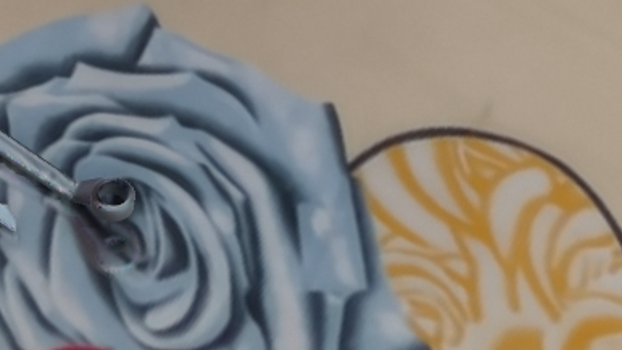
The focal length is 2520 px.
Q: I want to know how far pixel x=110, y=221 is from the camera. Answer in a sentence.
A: Pixel x=110, y=221 has a depth from the camera of 107.1 cm.
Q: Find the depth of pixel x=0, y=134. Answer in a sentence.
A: Measured from the camera, pixel x=0, y=134 is 109.1 cm away.
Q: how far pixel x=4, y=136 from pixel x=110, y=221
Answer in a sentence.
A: Pixel x=4, y=136 and pixel x=110, y=221 are 6.4 cm apart.
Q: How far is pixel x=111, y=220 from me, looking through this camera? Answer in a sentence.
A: Along the camera's viewing axis, pixel x=111, y=220 is 106.9 cm out.
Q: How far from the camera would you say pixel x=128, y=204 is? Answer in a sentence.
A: In this image, the depth of pixel x=128, y=204 is roughly 106.7 cm.
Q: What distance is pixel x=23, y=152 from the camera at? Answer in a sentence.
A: The picture puts pixel x=23, y=152 at a depth of 108.8 cm.
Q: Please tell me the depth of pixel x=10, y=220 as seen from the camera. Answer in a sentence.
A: The z-distance from the camera to pixel x=10, y=220 is 107.0 cm.
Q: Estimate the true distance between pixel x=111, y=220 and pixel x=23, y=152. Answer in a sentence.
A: The direct distance between pixel x=111, y=220 and pixel x=23, y=152 works out to 5.3 cm.
